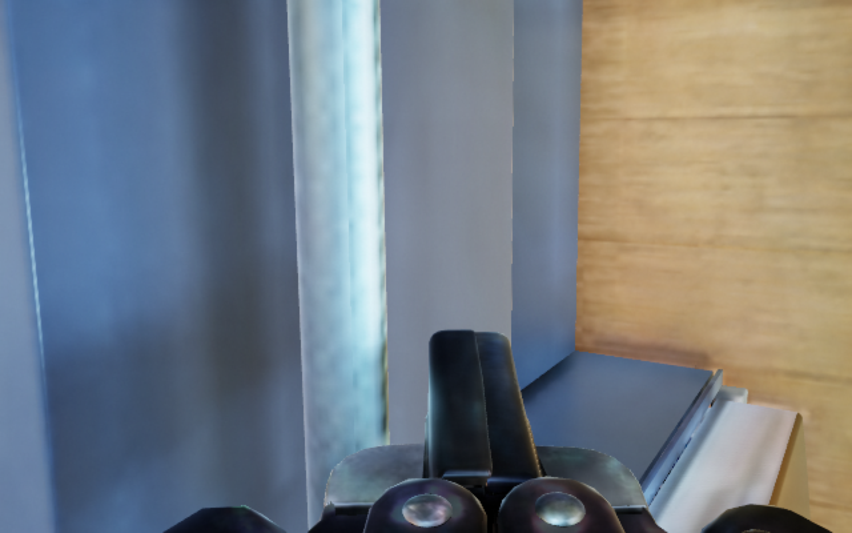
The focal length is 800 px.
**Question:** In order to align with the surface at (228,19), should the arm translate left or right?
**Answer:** Left

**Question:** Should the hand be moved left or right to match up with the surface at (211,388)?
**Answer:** Left

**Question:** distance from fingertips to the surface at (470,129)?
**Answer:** 0.105 m

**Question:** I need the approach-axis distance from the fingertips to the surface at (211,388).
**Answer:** 0.009 m

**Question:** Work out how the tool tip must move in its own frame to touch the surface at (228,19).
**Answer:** Left 0.039 m, up 0.052 m and forward 0.030 m

